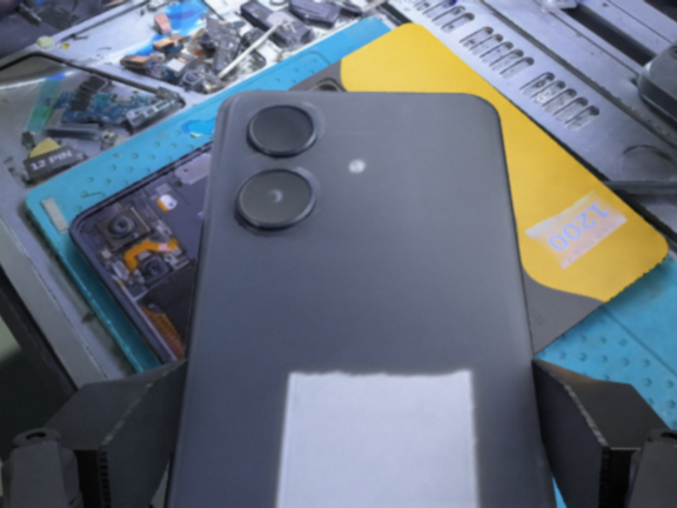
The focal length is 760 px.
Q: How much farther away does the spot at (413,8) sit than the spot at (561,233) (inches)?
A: The spot at (413,8) is farther from the camera than the spot at (561,233) by 3.2 inches.
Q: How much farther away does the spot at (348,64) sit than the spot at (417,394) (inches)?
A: The spot at (348,64) is farther from the camera than the spot at (417,394) by 7.1 inches.
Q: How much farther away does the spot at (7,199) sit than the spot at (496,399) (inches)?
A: The spot at (7,199) is farther from the camera than the spot at (496,399) by 6.1 inches.
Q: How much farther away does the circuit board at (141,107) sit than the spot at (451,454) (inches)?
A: The circuit board at (141,107) is farther from the camera than the spot at (451,454) by 7.3 inches.
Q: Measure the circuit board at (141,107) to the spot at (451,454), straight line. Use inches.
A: Between the circuit board at (141,107) and the spot at (451,454), the distance is 9.4 inches.
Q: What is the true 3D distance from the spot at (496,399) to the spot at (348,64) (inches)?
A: From the spot at (496,399) to the spot at (348,64) it is 8.6 inches.
